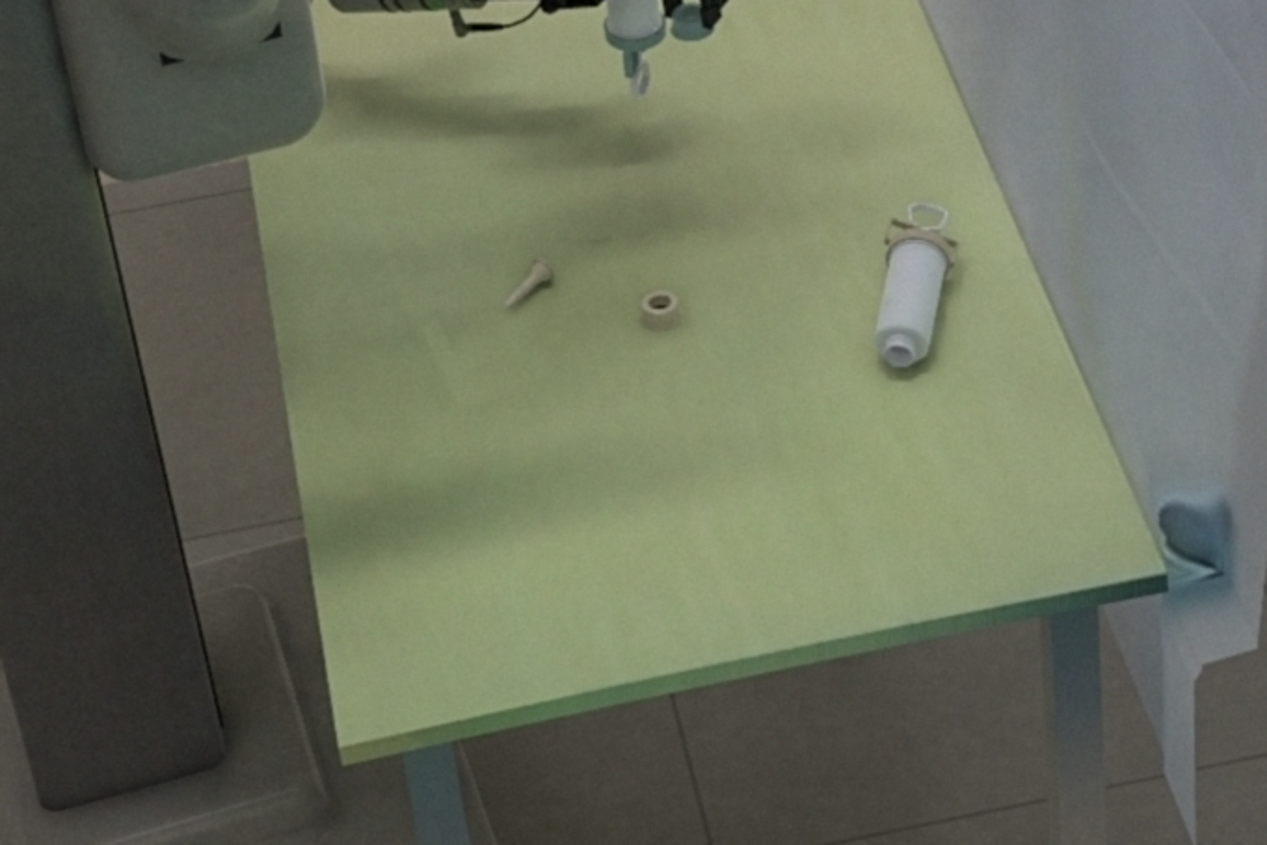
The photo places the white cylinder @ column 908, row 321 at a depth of 2.84 m.
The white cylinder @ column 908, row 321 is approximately 0.04 m in width.
